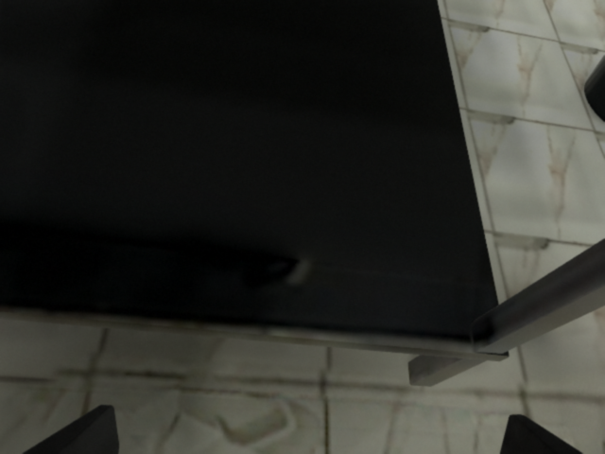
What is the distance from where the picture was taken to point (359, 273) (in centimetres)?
76.7

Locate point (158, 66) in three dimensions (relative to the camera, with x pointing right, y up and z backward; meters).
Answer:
(-0.280, 0.312, -0.907)

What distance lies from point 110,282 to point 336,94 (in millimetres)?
576

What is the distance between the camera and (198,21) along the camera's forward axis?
3.264ft

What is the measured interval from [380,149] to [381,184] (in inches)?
3.33

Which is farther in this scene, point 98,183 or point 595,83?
point 595,83

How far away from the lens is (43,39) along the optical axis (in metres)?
0.88

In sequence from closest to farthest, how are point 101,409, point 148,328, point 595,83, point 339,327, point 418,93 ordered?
point 101,409
point 148,328
point 339,327
point 418,93
point 595,83

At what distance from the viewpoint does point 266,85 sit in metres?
0.94

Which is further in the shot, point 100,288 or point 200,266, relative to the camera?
point 200,266

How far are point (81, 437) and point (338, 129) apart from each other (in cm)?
86.8

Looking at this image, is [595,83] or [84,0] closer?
[84,0]

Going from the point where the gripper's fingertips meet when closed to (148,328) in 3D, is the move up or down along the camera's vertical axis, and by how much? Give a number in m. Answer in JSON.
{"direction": "down", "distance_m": 0.099}

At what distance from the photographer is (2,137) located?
0.76 meters

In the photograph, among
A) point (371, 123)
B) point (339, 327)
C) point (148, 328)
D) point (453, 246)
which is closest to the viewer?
point (148, 328)

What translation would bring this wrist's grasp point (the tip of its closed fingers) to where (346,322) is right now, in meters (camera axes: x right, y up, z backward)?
(0.067, -0.100, -0.613)

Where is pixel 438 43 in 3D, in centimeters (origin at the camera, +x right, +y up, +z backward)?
(32.7, 44.3, -112.5)

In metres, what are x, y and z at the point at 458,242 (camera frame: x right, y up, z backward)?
(0.282, -0.028, -0.839)

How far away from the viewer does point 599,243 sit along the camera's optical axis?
1.700 feet

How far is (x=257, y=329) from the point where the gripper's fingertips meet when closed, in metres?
0.59

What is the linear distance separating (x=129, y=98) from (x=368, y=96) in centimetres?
47.6

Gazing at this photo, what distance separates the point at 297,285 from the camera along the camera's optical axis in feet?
2.41

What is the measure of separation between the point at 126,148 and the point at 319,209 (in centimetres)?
34.9

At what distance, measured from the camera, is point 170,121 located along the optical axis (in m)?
0.85

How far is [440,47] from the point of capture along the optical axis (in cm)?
111.8

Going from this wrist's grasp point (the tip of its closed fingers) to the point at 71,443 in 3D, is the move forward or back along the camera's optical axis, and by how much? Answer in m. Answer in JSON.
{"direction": "back", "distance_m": 0.020}

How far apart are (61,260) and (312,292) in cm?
37.4
